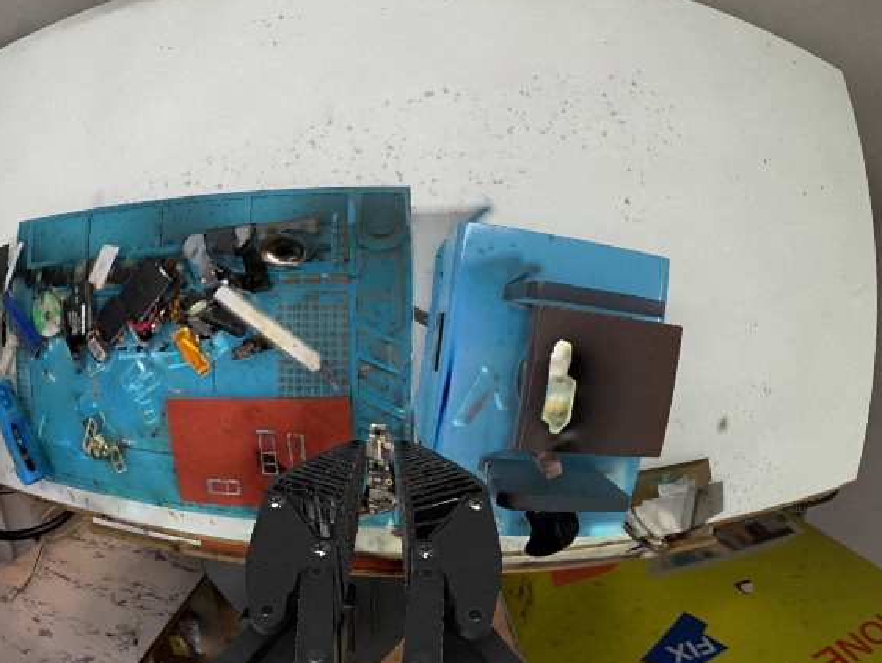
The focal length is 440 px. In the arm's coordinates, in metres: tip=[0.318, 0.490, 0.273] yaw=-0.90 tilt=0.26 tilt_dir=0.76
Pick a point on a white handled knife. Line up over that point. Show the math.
White handled knife: at (231, 302)
Spot straight below the gripper: (393, 377)
Error right in the image ≈ -0.138 m
Error up in the image ≈ 0.063 m
Image right, in the arm's axes = (cos(yaw), sin(yaw)) = (cos(-0.90), sin(-0.90)) = (0.622, -0.783)
Image up, in the arm's axes = (-sin(yaw), cos(yaw)) = (0.783, 0.622)
Move = error right · image right + error up · image up = -0.138 · (0.622, -0.783) + 0.063 · (0.783, 0.622) = (-0.037, 0.147) m
Target = tip + move = (0.318, 0.490) + (-0.037, 0.147) = (0.281, 0.637) m
Distance to move = √((-0.037)² + 0.147²) = 0.152 m
Already lined up (within 0.02 m)? 0.152 ≥ 0.02, so no
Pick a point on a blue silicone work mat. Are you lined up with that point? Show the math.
Blue silicone work mat: at (335, 300)
Spot straight below the gripper: (393, 377)
Error right in the image ≈ -0.049 m
Error up in the image ≈ 0.064 m
Image right, in the arm's axes = (cos(yaw), sin(yaw)) = (cos(-0.90), sin(-0.90)) = (0.622, -0.783)
Image up, in the arm's axes = (-sin(yaw), cos(yaw)) = (0.783, 0.622)
Move = error right · image right + error up · image up = -0.049 · (0.622, -0.783) + 0.064 · (0.783, 0.622) = (0.020, 0.078) m
Target = tip + move = (0.318, 0.490) + (0.020, 0.078) = (0.338, 0.568) m
Distance to move = √(0.020² + 0.078²) = 0.081 m
Lined up (within 0.02 m)? 0.081 ≥ 0.02, so no
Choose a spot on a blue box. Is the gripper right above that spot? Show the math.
Blue box: at (484, 302)
Spot straight below the gripper: (393, 377)
Error right in the image ≈ 0.060 m
Error up in the image ≈ 0.061 m
Image right, in the arm's axes = (cos(yaw), sin(yaw)) = (cos(-0.90), sin(-0.90)) = (0.622, -0.783)
Image up, in the arm's axes = (-sin(yaw), cos(yaw)) = (0.783, 0.622)
Move = error right · image right + error up · image up = 0.060 · (0.622, -0.783) + 0.061 · (0.783, 0.622) = (0.085, -0.009) m
Target = tip + move = (0.318, 0.490) + (0.085, -0.009) = (0.403, 0.481) m
Distance to move = √(0.085² + (-0.009)²) = 0.085 m
Lined up (within 0.02 m)? 0.085 ≥ 0.02, so no
